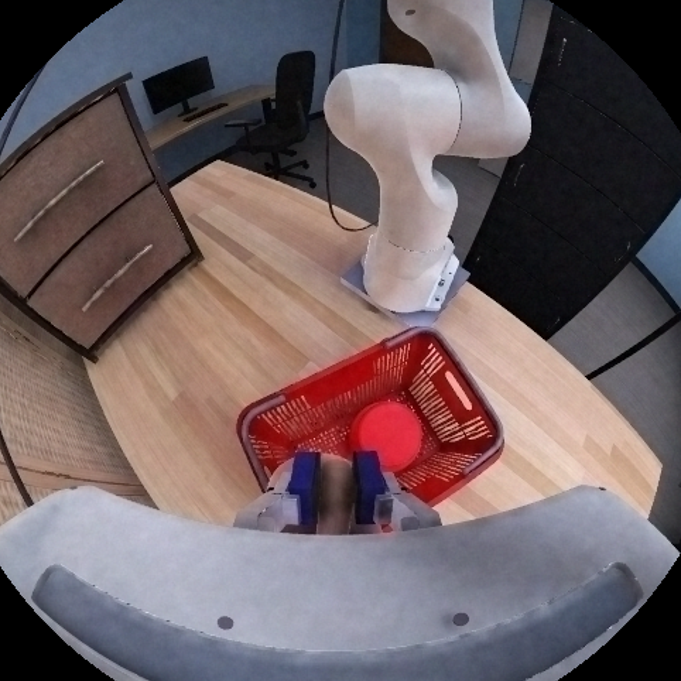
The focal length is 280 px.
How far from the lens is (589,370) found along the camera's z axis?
1262 millimetres

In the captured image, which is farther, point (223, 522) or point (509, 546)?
point (223, 522)

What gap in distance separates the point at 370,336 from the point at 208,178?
836 millimetres

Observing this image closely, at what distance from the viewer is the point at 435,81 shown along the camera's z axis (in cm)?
17.5

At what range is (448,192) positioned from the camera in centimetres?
30.6

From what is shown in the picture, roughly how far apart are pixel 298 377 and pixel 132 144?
0.53m

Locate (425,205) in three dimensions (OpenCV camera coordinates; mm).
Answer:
(105, -165, 303)

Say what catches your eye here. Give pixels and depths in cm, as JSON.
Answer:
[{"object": "red basket", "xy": [418, 351], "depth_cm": 38.3}, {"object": "brown drawer chest", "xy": [103, 206], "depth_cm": 32.9}, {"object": "red bowl", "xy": [376, 428], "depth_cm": 38.2}]

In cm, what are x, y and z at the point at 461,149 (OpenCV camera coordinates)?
(13.4, -21.2, 23.7)

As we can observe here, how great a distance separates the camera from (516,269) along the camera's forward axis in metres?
0.67

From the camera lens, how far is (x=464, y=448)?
349 mm

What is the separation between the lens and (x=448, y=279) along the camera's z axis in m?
0.52

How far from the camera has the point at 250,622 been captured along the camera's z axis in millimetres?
32

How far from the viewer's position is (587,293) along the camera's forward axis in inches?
20.68

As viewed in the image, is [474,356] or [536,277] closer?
[474,356]

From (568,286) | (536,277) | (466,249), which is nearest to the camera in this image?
(568,286)

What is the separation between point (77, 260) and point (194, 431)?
0.40 meters

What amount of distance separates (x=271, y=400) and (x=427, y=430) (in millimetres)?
266
